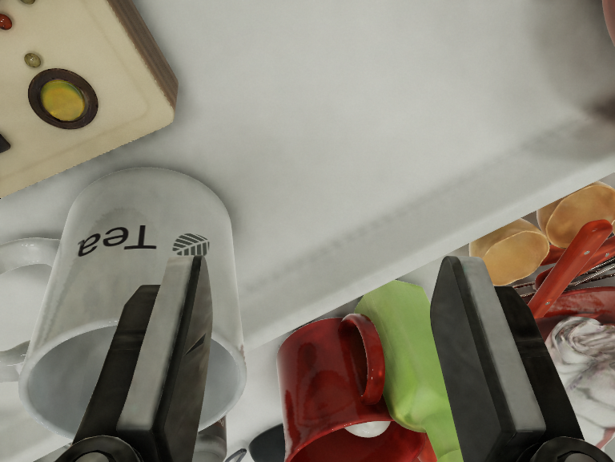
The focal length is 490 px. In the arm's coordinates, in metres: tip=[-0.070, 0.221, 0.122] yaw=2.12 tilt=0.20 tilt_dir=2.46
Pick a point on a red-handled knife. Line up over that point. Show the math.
Red-handled knife: pixel (589, 237)
Going straight down, the gripper lands at: (257, 53)
Error right in the picture: about 0.172 m
Error up in the picture: about -0.097 m
Picture right, in the arm's axes = (cos(yaw), sin(yaw)) = (cos(2.12), sin(2.12)) = (-0.522, 0.853)
Picture up, in the arm's axes = (-sin(yaw), cos(yaw)) = (-0.853, -0.522)
Move = error right * picture right + error up * picture up = 0.172 * (-0.522, 0.853) + (-0.097) * (-0.853, -0.522) = (-0.007, 0.197) m
Goal = tip + move = (-0.070, 0.221) + (-0.007, 0.197) = (-0.077, 0.418) m
Length of the move = sqrt((-0.007)^2 + 0.197^2) = 0.197 m
Already lined up (within 0.02 m)? 0.197 >= 0.02, so no
